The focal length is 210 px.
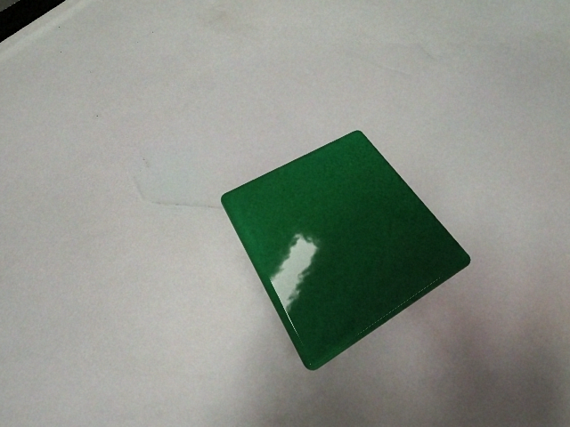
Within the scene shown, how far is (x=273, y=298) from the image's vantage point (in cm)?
5.0

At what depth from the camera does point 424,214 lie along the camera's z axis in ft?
0.185

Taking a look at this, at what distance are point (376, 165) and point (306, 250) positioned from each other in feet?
0.107

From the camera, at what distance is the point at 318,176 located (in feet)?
0.198

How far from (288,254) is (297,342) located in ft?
0.063

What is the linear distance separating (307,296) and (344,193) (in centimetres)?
2.9

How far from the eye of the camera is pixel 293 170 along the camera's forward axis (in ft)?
0.201

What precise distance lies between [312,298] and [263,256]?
0.049ft

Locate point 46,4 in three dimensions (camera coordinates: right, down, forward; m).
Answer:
(-0.204, -0.179, 0.183)

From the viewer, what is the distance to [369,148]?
0.064m

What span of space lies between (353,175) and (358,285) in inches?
1.16

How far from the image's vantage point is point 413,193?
0.059 metres

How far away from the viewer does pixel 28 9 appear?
0.176 meters

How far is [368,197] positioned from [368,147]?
17 mm

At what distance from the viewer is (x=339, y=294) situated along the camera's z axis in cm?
5.0

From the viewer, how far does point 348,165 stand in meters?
0.062

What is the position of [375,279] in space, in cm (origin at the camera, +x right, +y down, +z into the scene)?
(2.1, 1.6, 5.1)

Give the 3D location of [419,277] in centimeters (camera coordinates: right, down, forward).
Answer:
(3.2, 1.5, 5.1)
